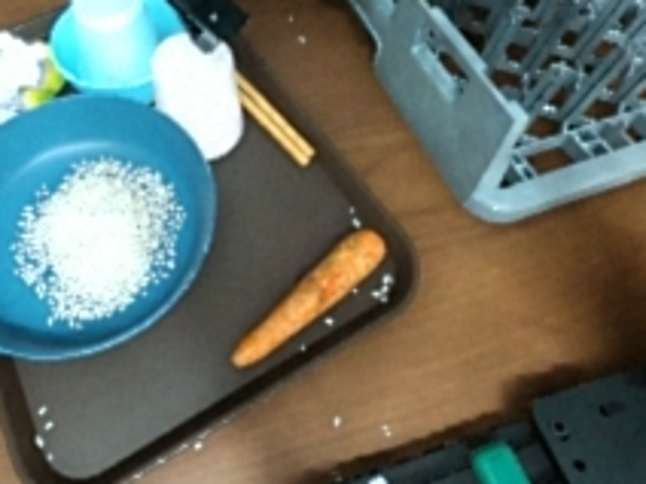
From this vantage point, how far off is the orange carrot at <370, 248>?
37 cm
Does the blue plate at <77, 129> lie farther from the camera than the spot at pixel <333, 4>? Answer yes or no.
no
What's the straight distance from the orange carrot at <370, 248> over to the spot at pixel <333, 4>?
28 cm
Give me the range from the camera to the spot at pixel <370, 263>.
37 cm
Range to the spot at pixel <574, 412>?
36 cm
